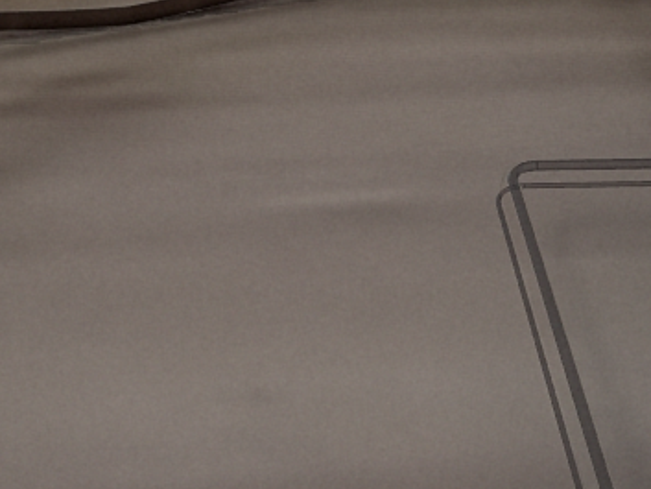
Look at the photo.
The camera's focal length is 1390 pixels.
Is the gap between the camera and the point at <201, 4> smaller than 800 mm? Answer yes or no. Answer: Yes.
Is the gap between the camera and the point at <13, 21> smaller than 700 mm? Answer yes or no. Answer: Yes.
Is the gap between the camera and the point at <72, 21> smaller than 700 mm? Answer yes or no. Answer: Yes.
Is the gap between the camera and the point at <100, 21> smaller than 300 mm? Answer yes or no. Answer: No.
